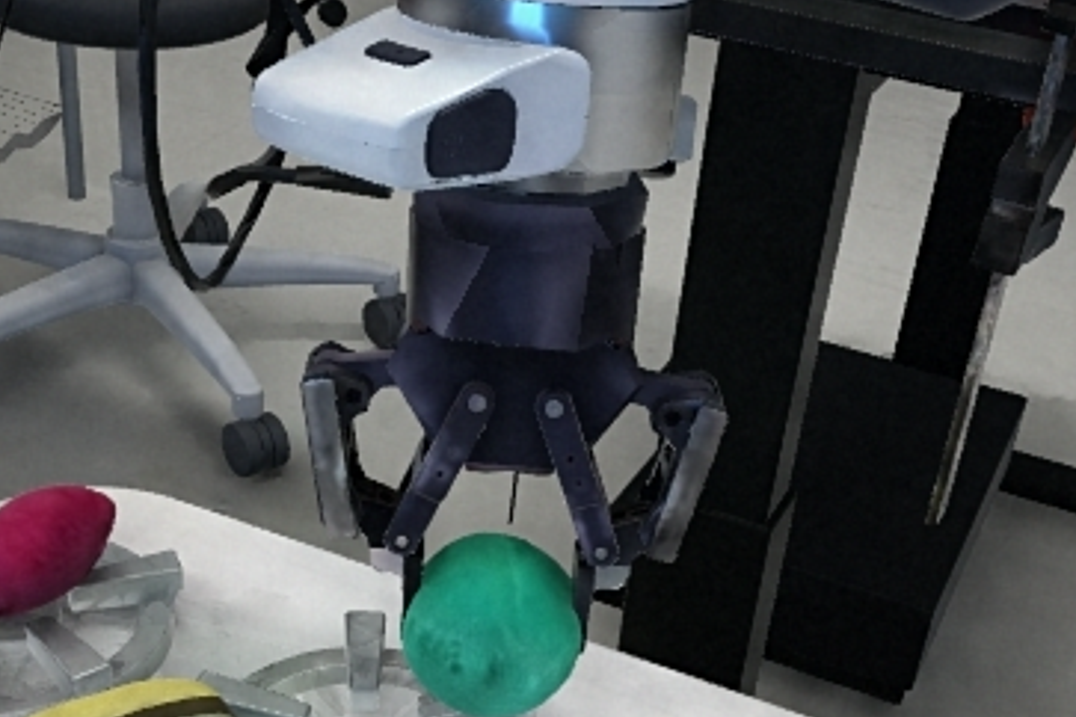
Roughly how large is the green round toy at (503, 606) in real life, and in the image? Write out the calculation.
Real size ≈ 6.5 cm
Endpoints: (455, 710), (532, 545)
Size in the image = √((532 − 455)² + (710 − 545)²) = 182 px
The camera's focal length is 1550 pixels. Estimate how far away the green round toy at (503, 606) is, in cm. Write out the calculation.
Depth = focal length × real size / size in the image = 1550 × 6.5 / 182 = 55.4 cm
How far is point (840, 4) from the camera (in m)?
0.68
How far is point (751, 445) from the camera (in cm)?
85.8
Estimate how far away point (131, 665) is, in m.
0.64
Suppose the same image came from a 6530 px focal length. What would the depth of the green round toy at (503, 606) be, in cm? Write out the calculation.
Depth = focal length × real size / size in the image = 6530 × 6.5 / 182 = 233.2 cm
